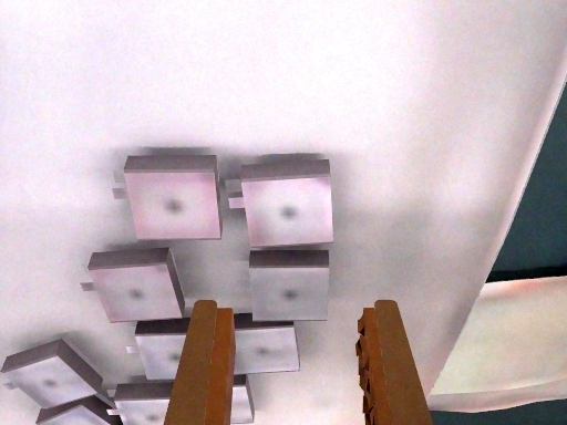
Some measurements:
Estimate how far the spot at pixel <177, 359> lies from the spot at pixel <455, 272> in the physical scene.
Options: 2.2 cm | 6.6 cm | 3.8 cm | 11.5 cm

6.6 cm

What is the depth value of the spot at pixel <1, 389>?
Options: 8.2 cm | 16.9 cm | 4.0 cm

16.9 cm

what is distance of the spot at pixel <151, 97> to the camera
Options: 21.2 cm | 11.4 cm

11.4 cm

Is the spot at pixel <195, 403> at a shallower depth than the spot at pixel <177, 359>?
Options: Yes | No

Yes

